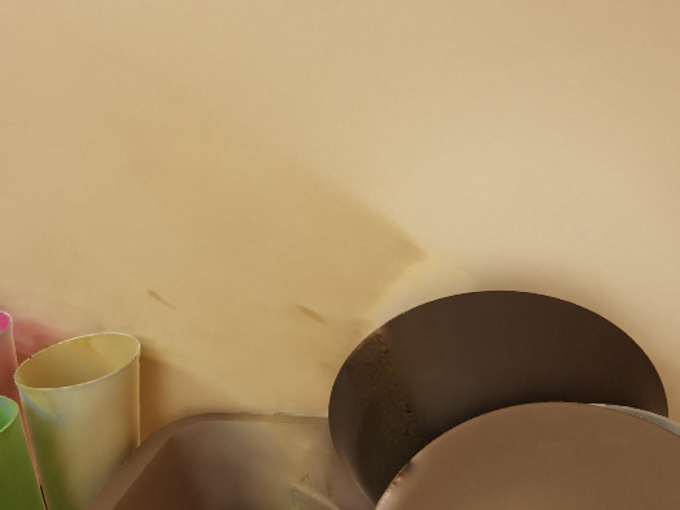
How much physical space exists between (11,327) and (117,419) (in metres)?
0.115

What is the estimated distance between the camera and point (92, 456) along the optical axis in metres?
0.377

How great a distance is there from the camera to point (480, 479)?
0.276 meters

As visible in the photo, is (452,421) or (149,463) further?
(149,463)

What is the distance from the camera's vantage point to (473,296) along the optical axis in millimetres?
320

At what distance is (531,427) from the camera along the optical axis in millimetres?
267

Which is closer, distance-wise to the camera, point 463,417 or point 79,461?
point 463,417

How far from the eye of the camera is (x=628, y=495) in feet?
0.871

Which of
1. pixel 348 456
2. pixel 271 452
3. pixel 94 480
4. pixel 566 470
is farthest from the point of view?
pixel 271 452

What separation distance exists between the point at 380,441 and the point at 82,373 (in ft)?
0.895

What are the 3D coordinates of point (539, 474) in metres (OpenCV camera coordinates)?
(0.108, 0.119, 0.273)

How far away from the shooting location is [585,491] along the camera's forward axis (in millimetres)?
270

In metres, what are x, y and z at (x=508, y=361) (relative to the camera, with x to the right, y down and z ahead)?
(0.097, 0.062, 0.295)

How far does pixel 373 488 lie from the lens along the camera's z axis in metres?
0.340

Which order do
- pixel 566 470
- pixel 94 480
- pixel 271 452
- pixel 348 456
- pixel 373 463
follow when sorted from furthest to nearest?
pixel 271 452
pixel 94 480
pixel 348 456
pixel 373 463
pixel 566 470

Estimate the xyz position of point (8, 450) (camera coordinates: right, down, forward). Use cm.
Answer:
(-20.1, 11.9, 30.4)

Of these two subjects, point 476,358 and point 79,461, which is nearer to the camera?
point 476,358

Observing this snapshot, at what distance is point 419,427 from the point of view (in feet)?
0.996

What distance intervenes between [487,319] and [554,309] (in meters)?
0.042

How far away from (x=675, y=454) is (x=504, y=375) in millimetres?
88

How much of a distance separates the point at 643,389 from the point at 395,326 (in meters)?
0.156

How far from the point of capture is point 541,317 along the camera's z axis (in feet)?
1.015

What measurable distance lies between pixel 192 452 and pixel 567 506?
11.55 inches
